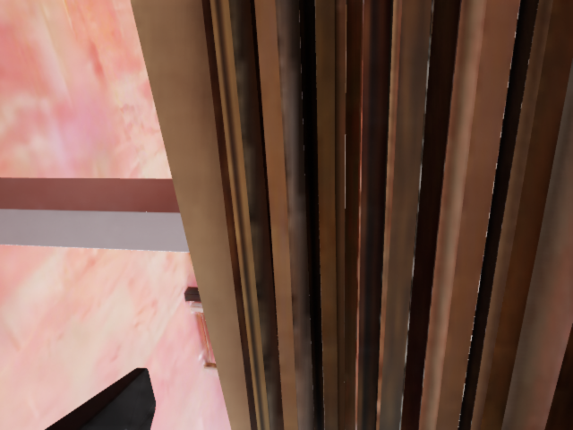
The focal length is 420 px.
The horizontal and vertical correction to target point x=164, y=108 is 0.04 m to the left and 0.07 m up.
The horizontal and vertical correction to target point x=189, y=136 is 0.03 m to the left and 0.06 m up.
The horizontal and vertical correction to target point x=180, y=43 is 0.03 m to the left and 0.08 m up.
